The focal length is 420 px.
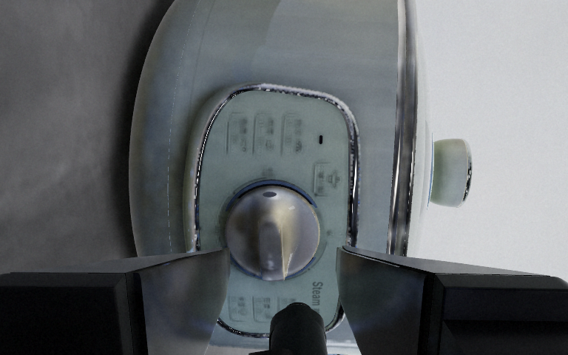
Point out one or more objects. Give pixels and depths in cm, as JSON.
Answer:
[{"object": "clear steamer lid", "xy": [427, 177], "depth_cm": 20.5}]

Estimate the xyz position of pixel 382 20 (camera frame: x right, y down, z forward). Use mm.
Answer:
(45, -72, 193)

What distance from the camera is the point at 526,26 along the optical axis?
535 millimetres

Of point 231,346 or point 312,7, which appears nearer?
point 312,7

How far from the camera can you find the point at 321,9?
198mm

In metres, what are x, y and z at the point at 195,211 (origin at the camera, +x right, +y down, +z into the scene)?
(-0.036, 0.014, 0.171)

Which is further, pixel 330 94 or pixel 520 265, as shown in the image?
pixel 520 265

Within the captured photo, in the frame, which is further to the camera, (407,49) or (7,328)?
(407,49)

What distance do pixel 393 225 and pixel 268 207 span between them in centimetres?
5.4

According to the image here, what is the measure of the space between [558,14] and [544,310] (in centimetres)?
58.5

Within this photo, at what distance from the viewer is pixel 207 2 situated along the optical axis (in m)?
0.20

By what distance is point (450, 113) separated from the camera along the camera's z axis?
591 mm

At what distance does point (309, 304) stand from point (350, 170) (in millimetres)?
62

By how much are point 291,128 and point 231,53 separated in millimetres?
48

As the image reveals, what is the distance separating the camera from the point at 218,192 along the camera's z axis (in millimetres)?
170

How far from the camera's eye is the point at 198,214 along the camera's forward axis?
0.565 feet

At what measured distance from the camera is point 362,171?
175 millimetres

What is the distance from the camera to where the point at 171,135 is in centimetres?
18.3
